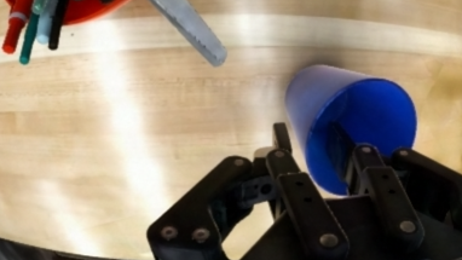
The lateral correction needed for the point at (381, 92) is to the right.
Measured left/right from the fingertips, the point at (52, 74) sits 21.8 cm to the left.
From the wrist cam's viewpoint, getting the tool on the point at (381, 92) means going up.
